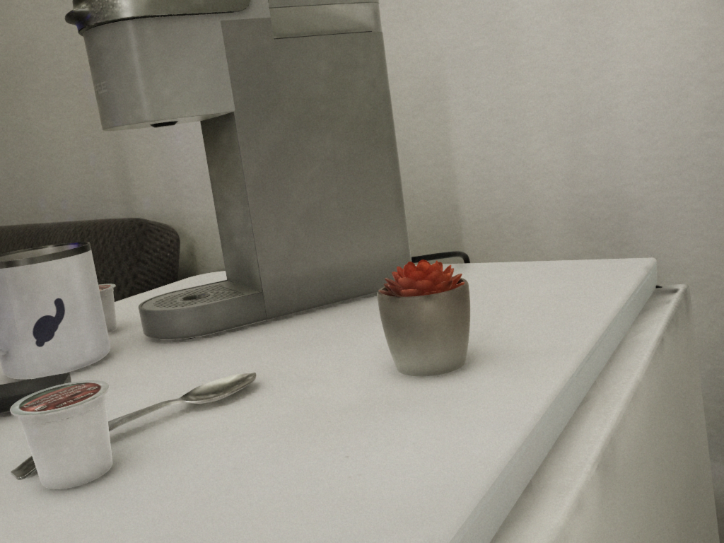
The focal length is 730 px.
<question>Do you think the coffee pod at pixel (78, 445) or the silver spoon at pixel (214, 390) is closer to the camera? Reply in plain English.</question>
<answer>The closer one is the coffee pod.</answer>
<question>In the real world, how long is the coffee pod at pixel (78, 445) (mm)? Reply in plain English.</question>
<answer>Maybe 57 millimeters.</answer>
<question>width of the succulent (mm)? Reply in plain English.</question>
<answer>Just about 58 millimeters.</answer>
